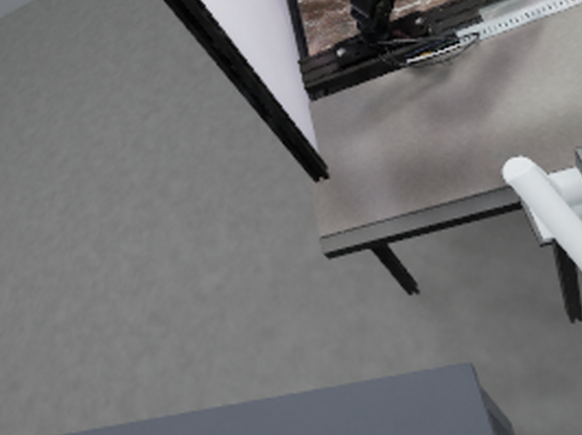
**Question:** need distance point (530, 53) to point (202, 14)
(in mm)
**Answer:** 675

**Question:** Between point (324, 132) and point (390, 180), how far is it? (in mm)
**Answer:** 186

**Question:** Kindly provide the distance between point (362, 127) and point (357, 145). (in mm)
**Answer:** 41

